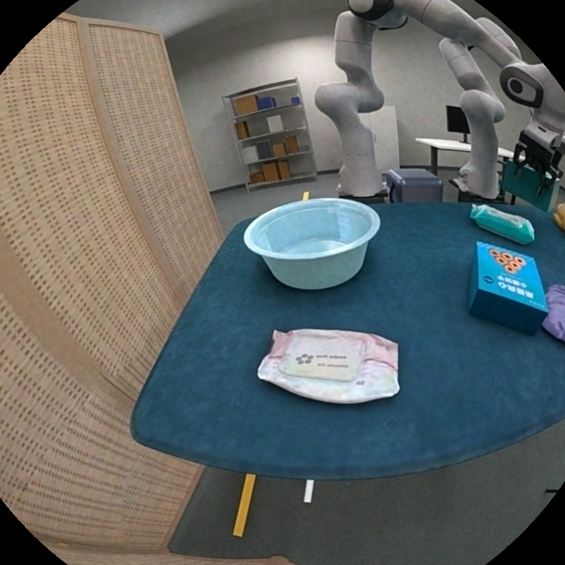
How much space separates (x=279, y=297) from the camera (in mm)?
430

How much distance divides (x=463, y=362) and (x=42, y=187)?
85.3cm

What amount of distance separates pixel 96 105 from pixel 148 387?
824mm

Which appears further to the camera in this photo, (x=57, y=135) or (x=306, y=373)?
(x=57, y=135)

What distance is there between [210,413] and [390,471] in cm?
22.8

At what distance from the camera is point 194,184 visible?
102.9 centimetres

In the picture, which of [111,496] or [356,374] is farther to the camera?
[111,496]

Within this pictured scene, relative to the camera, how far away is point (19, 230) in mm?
261

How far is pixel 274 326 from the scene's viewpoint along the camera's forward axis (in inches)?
14.80

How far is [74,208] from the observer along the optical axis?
16.76 inches

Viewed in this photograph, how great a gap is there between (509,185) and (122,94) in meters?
1.288

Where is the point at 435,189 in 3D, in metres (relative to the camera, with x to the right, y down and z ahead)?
(0.601, -0.365, 0.762)

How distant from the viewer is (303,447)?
0.219 m

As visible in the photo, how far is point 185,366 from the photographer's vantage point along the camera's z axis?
13.37 inches

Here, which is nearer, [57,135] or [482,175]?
[57,135]

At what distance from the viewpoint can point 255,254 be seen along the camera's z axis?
1.865 feet

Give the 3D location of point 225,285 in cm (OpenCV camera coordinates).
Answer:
(-12.0, 0.6, 49.2)
